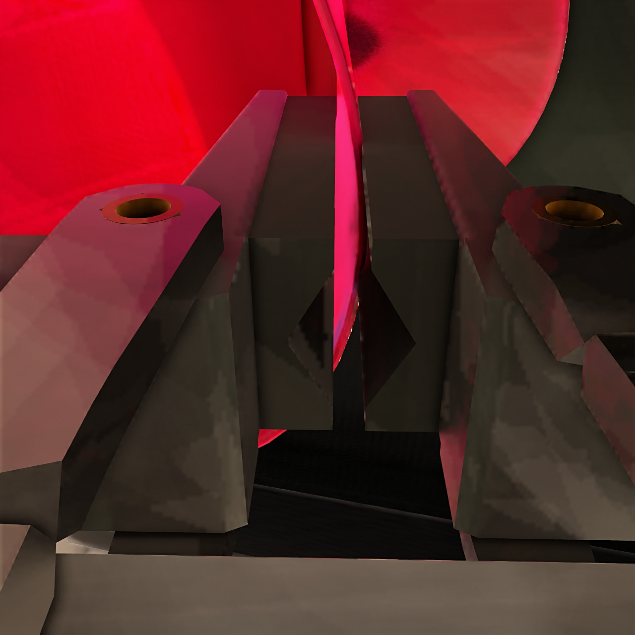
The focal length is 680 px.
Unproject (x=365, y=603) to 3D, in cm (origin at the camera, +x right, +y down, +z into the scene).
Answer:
(0.2, 1.1, 2.7)

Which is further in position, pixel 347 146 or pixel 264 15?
pixel 264 15

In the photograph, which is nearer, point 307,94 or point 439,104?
point 439,104

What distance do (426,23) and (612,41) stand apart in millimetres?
66

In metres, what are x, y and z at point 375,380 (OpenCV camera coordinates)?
(0.006, 0.006, 0.070)

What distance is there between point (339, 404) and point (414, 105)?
0.248 metres

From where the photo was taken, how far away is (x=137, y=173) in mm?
166

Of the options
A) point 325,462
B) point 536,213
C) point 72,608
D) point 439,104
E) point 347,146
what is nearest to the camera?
point 72,608

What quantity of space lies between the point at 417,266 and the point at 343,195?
73 mm

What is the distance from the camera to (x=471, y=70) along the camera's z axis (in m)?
0.190

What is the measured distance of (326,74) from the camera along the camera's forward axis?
199mm

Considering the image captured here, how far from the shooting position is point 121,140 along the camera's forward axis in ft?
0.530

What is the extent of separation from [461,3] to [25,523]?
0.611 ft

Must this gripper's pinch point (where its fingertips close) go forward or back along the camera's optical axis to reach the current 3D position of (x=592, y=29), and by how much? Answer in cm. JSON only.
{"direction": "forward", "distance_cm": 9.9}

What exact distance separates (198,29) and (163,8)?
1.1 centimetres

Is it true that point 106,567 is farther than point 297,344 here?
No

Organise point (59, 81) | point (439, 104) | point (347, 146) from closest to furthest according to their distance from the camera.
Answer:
point (439, 104), point (347, 146), point (59, 81)

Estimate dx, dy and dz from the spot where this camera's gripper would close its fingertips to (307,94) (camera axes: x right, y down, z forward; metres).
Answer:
(-0.007, -0.043, 0.095)

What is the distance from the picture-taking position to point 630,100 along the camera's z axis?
0.217 meters

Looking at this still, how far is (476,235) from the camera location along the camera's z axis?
0.189ft

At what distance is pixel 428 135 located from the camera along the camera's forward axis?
8.4 cm

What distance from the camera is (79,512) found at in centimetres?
2.9

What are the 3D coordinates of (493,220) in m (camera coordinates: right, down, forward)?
(0.016, -0.009, 0.060)

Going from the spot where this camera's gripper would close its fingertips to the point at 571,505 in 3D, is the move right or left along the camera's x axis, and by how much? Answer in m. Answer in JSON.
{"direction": "right", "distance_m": 0.017}

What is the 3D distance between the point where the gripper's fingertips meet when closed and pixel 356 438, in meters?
0.253

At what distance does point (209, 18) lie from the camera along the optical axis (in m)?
0.168

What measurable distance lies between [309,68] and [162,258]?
171 mm
